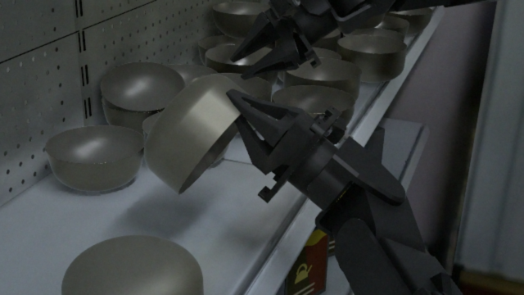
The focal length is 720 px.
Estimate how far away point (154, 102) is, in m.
1.103
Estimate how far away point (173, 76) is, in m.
1.102
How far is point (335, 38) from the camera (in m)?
1.378
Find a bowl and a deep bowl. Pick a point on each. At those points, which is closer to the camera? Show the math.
Bowl: at (93, 147), depth: about 96.8 cm
Deep bowl: at (384, 56), depth: about 128.0 cm
Comparison: 96.8 < 128.0
Closer to the camera: bowl
